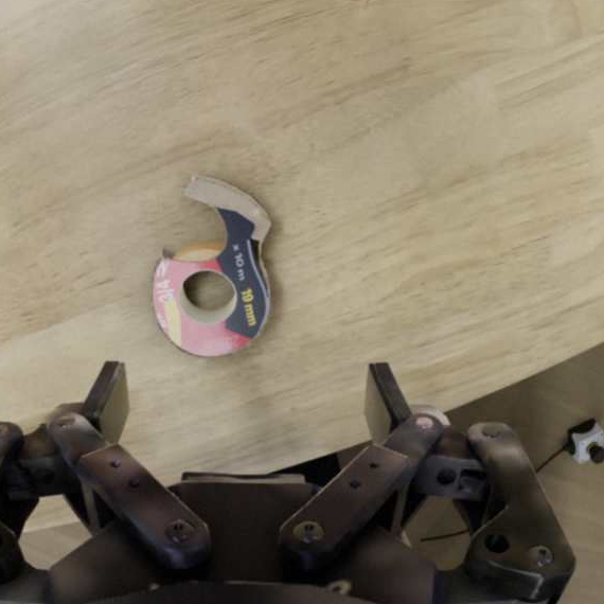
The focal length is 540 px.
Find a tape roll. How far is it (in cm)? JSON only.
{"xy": [229, 337], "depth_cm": 27.3}
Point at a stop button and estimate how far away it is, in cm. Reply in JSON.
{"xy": [583, 448], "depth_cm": 105.9}
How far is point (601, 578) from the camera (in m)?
1.297
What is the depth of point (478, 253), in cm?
28.0
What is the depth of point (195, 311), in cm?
28.1
